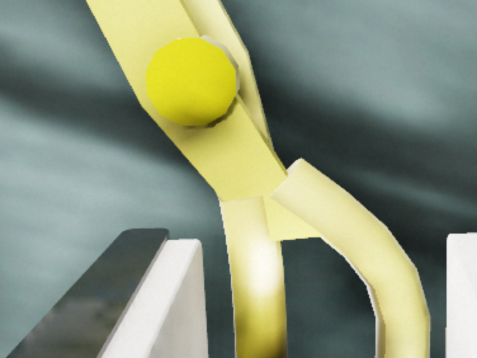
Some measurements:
| the point at x=459, y=174 distance along gripper axis | 0.7 inches |
| gripper translation to the point at x=20, y=338 | 1.4 inches left / 0.4 inches down / 0.7 inches forward |
| the point at x=459, y=174 lateral offset relative to the gripper | 0.6 inches right |
